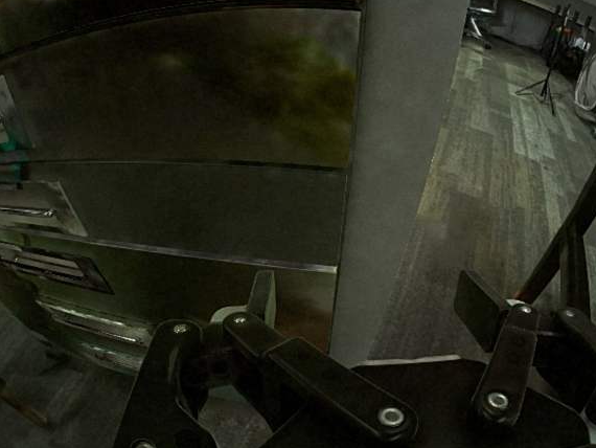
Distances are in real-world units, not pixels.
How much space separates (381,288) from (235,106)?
0.171 meters

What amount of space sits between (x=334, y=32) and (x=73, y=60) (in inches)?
5.24

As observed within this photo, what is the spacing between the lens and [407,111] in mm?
151

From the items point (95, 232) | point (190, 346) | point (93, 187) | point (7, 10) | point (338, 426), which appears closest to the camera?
point (338, 426)

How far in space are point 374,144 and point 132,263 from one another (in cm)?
21.1

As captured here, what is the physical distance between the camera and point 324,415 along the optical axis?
6.6 cm

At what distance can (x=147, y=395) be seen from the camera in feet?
0.221

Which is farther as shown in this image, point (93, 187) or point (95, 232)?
point (95, 232)

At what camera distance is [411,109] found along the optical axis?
0.150 metres

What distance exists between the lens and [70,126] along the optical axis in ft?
0.557

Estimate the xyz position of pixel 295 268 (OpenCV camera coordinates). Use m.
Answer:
(-0.002, 0.030, 0.229)

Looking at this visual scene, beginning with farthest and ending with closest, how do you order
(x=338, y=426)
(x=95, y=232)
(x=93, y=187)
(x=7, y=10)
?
(x=95, y=232)
(x=93, y=187)
(x=7, y=10)
(x=338, y=426)

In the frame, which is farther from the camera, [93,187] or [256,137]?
[93,187]

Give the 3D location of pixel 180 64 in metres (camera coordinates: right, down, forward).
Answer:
(-0.054, -0.073, 0.139)

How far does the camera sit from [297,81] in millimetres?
139

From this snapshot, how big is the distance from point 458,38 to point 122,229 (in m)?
0.242

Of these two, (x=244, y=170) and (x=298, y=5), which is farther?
(x=244, y=170)

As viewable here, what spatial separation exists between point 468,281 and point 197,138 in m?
0.148

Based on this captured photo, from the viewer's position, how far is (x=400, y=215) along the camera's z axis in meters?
0.197

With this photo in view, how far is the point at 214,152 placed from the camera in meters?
0.172

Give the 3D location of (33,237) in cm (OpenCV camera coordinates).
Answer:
(-25.6, 0.9, 26.3)

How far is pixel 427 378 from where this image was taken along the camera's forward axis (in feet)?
0.253
